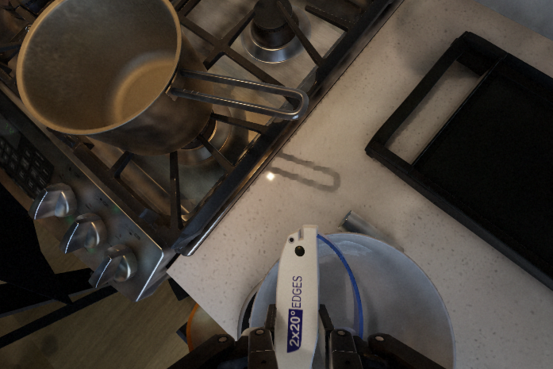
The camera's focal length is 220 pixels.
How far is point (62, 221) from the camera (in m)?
0.35
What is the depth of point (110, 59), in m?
0.30
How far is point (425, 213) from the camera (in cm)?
30.7
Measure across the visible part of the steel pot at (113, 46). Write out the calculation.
True size ≈ 15.3 cm
Edge pixels: (141, 155), (180, 22)
Apparent size = √((180 − 141)² + (155 − 22)²) = 139 px
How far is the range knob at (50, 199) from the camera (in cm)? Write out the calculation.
True size ≈ 4.9 cm
Edge pixels: (50, 184), (52, 217)
Apparent size = √((52 − 50)² + (217 − 184)²) = 33 px
Distance from the camera = focal length × true size ÷ apparent size = 220 × 4.9 ÷ 33 = 32.7 cm
